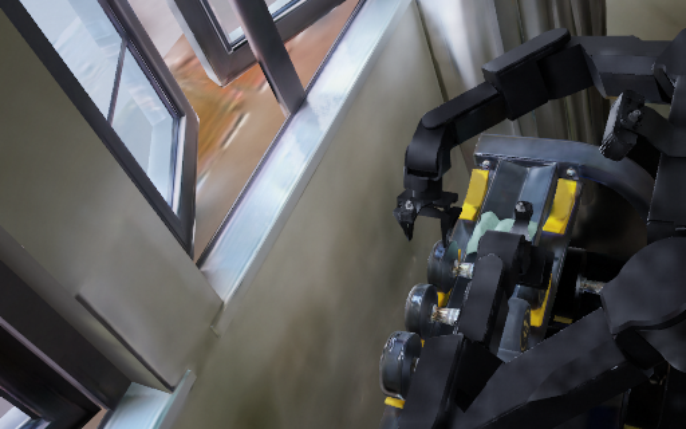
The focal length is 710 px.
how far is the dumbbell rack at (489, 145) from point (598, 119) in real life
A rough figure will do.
0.7 m

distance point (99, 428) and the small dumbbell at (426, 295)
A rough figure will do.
0.6 m

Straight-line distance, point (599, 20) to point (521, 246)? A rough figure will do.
1.2 m

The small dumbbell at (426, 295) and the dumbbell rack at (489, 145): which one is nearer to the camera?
the small dumbbell

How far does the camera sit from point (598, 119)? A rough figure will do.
2.2 m

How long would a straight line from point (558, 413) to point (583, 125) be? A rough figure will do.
1.5 m

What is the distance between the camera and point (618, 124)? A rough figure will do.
0.9 m

